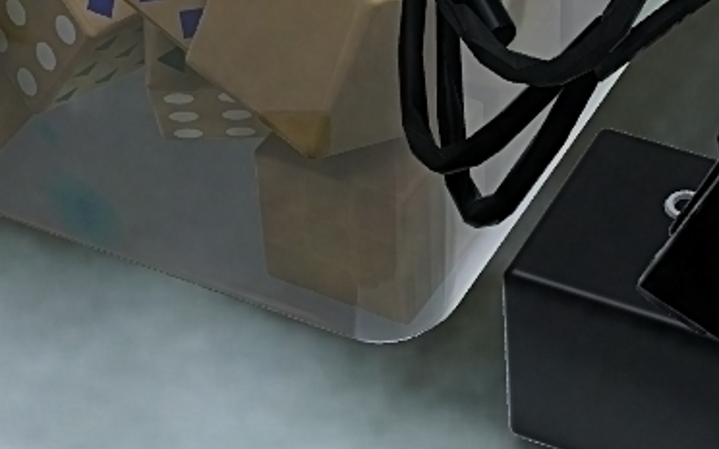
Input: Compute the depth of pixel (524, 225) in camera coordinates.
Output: around 0.797 m
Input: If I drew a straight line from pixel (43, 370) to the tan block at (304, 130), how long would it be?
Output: around 0.132 m
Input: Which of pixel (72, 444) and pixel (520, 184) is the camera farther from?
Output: pixel (72, 444)
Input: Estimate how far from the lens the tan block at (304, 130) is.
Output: around 0.688 m
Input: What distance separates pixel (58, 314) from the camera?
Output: around 0.776 m
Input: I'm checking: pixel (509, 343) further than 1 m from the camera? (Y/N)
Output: N
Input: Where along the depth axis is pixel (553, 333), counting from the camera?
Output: around 0.682 m
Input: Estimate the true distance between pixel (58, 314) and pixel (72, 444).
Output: around 0.059 m
